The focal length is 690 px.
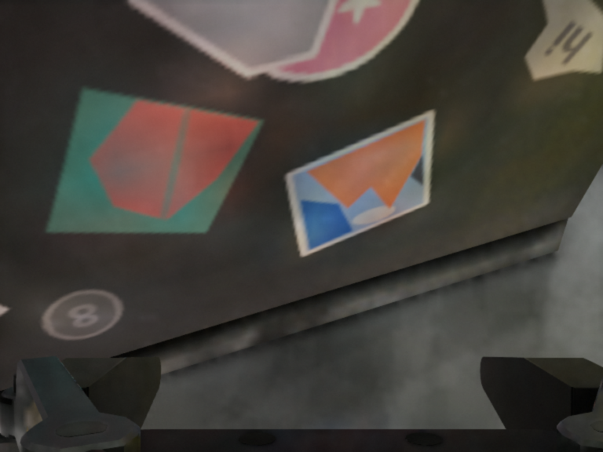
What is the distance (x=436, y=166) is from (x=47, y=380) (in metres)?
0.145

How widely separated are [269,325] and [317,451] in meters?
0.161

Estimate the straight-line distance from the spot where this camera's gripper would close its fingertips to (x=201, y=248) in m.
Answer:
0.045

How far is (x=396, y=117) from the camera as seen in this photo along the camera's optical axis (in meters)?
0.181

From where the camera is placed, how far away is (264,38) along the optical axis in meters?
0.145

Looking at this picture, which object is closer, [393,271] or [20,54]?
[20,54]

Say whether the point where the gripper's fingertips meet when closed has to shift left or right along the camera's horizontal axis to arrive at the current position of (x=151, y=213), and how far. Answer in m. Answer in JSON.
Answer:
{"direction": "left", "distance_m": 0.042}

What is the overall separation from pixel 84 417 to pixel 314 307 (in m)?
0.174

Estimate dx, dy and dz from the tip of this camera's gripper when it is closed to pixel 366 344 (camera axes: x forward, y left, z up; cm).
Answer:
(6.7, -1.8, -0.8)

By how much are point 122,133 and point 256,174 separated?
0.039 meters

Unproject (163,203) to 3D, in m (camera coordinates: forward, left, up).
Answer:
(0.172, 0.034, 0.006)

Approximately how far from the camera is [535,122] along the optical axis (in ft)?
0.682

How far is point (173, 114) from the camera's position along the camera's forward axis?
0.151 meters

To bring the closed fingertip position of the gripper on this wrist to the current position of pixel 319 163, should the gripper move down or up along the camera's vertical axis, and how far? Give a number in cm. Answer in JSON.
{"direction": "up", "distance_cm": 5.1}

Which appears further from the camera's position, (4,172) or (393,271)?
(393,271)

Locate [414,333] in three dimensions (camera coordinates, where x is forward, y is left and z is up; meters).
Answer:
(0.249, -0.041, -0.039)

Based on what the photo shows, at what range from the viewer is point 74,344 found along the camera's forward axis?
0.671 ft

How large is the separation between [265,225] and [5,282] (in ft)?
0.228

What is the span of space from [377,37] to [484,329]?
0.436 feet

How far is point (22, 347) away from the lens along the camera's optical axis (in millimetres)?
195

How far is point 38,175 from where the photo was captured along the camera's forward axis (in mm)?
150

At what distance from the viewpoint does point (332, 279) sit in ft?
0.766

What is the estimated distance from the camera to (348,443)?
0.081 m

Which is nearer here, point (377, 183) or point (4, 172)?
point (4, 172)

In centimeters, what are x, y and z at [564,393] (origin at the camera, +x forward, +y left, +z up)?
(11.7, -4.4, -2.8)

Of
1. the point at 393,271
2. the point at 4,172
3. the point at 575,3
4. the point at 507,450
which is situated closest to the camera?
the point at 507,450

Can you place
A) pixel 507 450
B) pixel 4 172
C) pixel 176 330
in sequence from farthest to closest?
pixel 176 330
pixel 4 172
pixel 507 450
